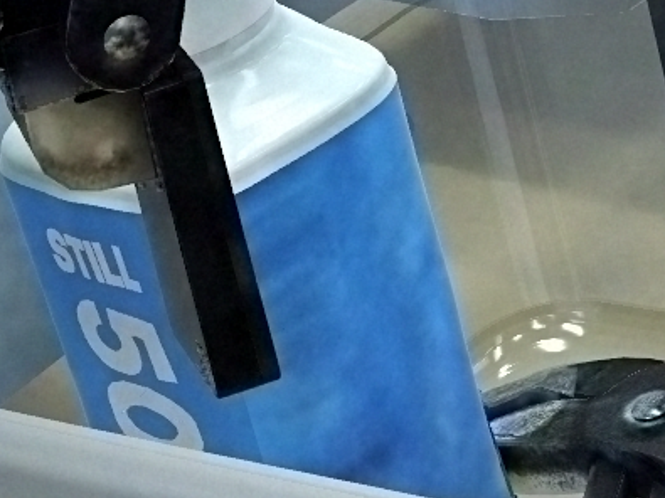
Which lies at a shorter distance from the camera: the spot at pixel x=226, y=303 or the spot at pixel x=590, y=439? The spot at pixel x=226, y=303.
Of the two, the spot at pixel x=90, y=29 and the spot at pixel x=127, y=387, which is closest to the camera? The spot at pixel x=90, y=29.
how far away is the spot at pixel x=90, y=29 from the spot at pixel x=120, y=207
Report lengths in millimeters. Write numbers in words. Two hundred ninety-seven millimetres.
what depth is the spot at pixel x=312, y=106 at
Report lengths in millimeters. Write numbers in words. Seven hundred sixty-four millimetres.
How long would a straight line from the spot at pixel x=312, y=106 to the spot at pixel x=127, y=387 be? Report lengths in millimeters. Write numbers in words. Sixty-two millimetres.
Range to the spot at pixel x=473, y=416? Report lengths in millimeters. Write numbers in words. Eight hundred three millimetres.
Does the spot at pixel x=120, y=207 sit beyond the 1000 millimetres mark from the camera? No.
